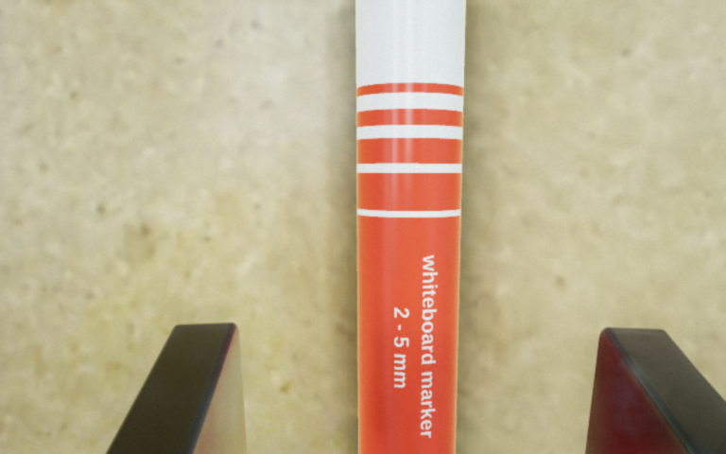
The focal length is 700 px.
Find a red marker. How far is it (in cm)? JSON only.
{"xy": [389, 298], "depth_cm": 11.2}
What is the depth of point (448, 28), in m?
0.109
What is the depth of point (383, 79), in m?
0.109
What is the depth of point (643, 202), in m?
0.128
